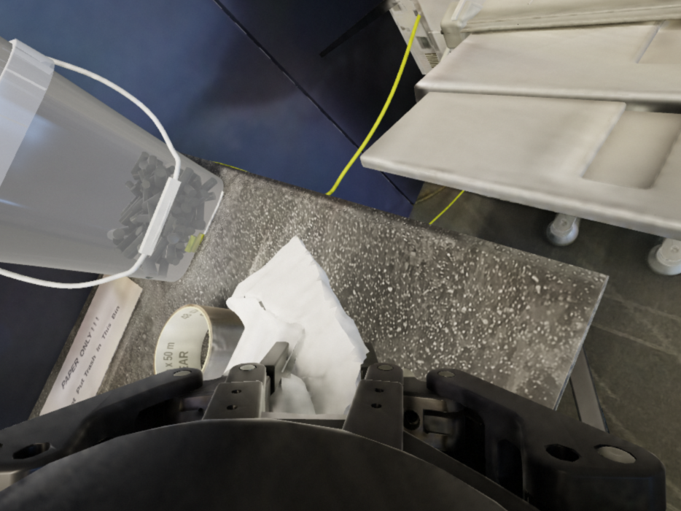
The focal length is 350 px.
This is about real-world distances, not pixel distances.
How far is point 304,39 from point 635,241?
3.123ft

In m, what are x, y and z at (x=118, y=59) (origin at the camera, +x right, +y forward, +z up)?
(-0.323, 0.506, 0.286)

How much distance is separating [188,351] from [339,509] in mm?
406

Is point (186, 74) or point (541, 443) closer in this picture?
point (541, 443)

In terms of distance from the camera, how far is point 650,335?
84.5cm

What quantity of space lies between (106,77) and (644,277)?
119.9cm

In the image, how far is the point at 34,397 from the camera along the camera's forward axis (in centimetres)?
57.1

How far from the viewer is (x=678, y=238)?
0.152 meters

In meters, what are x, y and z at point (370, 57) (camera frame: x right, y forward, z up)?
(0.077, 0.885, 0.506)

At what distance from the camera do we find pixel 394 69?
96.7cm

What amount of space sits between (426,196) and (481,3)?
942 millimetres

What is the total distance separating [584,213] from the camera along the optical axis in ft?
0.565

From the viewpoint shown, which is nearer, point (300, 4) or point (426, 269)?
point (426, 269)

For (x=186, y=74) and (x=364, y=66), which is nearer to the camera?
(x=186, y=74)

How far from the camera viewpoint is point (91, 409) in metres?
0.085

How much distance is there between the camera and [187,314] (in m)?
0.363

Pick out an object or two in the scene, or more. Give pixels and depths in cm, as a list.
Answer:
- clear plastic bucket (64,142): 30.6 cm

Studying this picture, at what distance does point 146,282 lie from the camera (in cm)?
49.7
